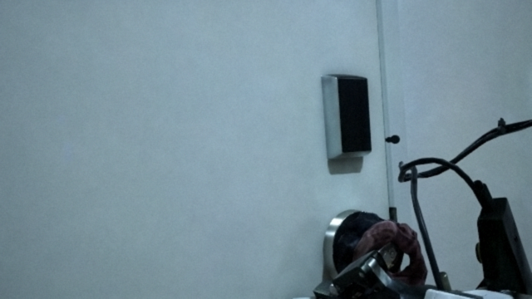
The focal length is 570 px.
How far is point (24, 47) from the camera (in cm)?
47.0
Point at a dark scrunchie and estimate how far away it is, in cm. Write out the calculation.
Pixel: (349, 241)
Edge pixels: (338, 256), (374, 213)
Apparent span = √((374 − 338)² + (256 − 213)²) = 56 px
True span ≈ 6.7 cm
Depth = focal length × true span / apparent span = 570 × 6.7 / 56 = 68.2 cm
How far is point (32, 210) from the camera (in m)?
0.469
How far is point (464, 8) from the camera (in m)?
0.847
